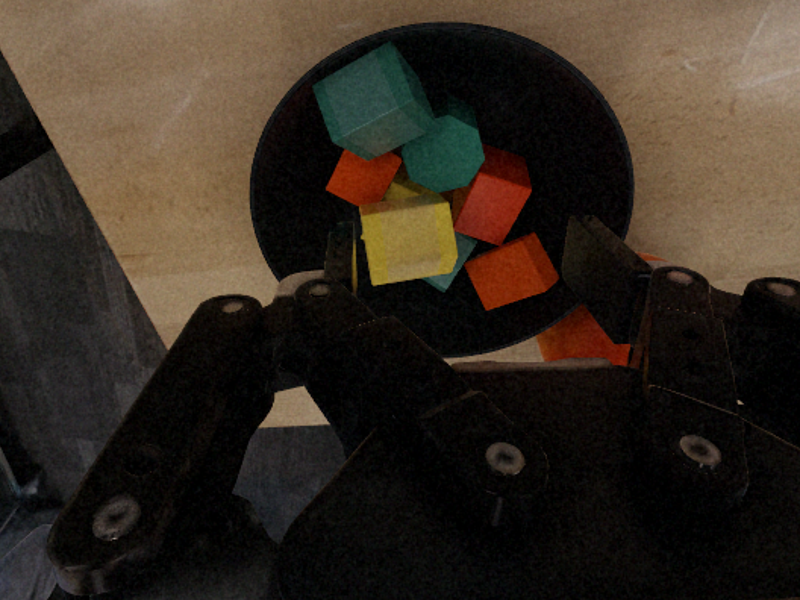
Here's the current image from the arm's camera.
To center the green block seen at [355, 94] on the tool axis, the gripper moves 3.2 cm left and 3.8 cm up.
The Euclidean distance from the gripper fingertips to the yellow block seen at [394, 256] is 6.2 cm.
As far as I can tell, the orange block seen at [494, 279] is 25.8 cm from the camera.
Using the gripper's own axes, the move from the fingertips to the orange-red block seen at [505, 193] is 4.0 cm right, 1.2 cm down and 7.7 cm forward.
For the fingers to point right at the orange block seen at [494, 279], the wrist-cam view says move down.
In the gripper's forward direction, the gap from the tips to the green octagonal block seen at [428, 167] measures 8.3 cm.
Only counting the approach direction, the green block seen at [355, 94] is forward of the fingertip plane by 5.5 cm.
